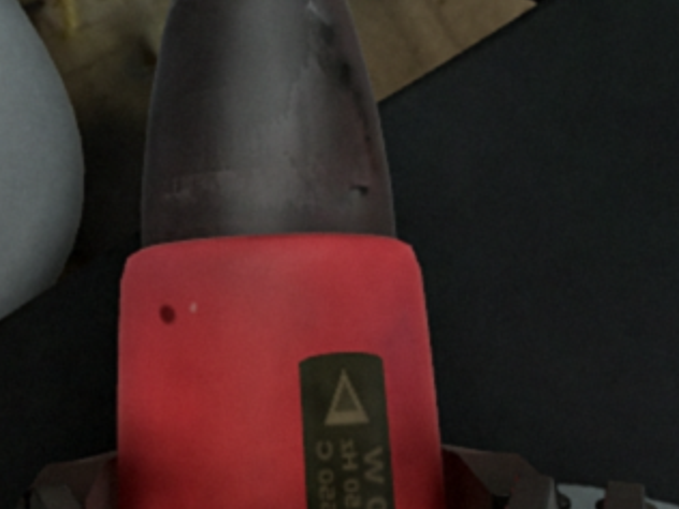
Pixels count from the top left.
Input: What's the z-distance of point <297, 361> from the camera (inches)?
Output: 7.2 inches
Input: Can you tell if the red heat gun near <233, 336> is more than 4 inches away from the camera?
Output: Yes
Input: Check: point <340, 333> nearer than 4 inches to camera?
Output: No
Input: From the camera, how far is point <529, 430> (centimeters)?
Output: 30.5 centimeters
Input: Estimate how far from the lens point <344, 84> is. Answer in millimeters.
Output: 204 millimeters
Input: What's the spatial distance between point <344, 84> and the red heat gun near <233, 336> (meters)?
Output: 0.063 meters
